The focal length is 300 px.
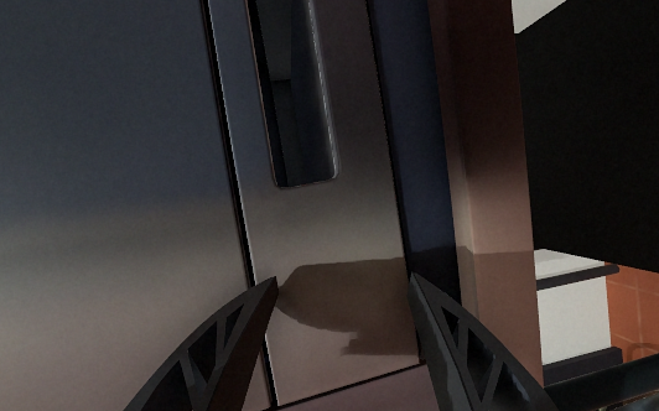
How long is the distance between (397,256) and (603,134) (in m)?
0.582

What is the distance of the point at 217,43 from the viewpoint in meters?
0.120

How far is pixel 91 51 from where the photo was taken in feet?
0.369

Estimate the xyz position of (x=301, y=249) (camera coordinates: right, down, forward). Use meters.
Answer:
(-0.011, 0.019, 0.127)

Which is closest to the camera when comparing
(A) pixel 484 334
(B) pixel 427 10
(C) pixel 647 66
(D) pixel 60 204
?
(A) pixel 484 334

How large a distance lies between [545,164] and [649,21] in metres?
0.269

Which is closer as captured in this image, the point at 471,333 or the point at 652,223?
the point at 471,333

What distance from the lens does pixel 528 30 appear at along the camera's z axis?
603 mm

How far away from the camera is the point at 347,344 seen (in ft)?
0.432

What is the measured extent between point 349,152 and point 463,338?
8.1 centimetres

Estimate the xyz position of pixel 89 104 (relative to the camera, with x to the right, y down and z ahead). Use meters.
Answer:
(-0.088, -0.037, 0.113)

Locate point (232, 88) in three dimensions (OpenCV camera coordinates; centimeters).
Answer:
(-3.9, -4.7, 12.1)

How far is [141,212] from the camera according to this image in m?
0.116

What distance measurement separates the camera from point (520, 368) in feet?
0.264

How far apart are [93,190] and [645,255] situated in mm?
685

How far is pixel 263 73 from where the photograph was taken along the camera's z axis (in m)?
0.450

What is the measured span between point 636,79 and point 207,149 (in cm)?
62.7

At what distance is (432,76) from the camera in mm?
137

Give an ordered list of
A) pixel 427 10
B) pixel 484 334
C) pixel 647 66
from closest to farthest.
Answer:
pixel 484 334 → pixel 427 10 → pixel 647 66

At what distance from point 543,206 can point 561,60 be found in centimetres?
29.2

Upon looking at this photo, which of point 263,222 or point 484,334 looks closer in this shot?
point 484,334

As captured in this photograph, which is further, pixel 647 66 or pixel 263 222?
pixel 647 66

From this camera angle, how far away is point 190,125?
0.389 ft
